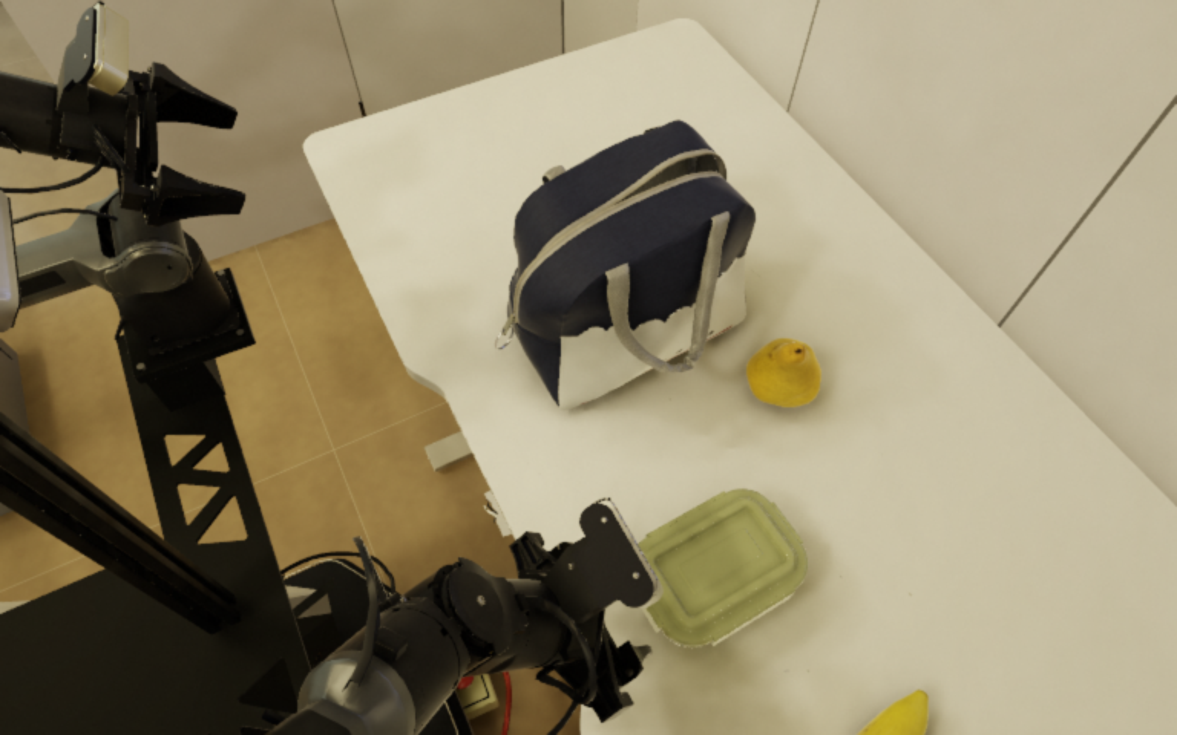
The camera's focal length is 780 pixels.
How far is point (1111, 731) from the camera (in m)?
0.639
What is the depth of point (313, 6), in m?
1.525
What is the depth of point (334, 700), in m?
0.342
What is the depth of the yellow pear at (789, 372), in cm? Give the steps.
Actual span: about 7.2 cm
Endpoints: (746, 372), (821, 372)
Span in the image = 821 - 746 = 75 px
Depth = focal length * actual span / span in the image = 780 * 7.2 / 75 = 74.9 cm
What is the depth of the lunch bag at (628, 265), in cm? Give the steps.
Actual span: about 24.3 cm
Endpoints: (507, 313), (755, 215)
Span in the image = sqrt((755 - 507)^2 + (313 - 215)^2) = 267 px
Depth = focal length * actual span / span in the image = 780 * 24.3 / 267 = 71.0 cm
